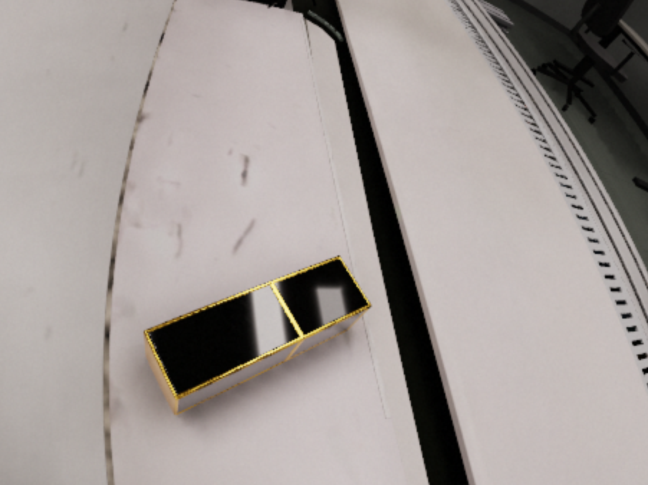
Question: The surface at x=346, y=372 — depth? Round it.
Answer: Approx. 16 centimetres.

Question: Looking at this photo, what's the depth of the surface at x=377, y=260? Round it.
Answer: Approx. 20 centimetres.

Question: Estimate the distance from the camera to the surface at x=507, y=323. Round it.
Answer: Approx. 20 centimetres.

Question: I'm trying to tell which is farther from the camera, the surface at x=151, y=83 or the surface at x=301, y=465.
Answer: The surface at x=151, y=83.

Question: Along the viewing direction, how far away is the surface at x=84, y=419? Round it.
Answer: Approx. 12 centimetres.

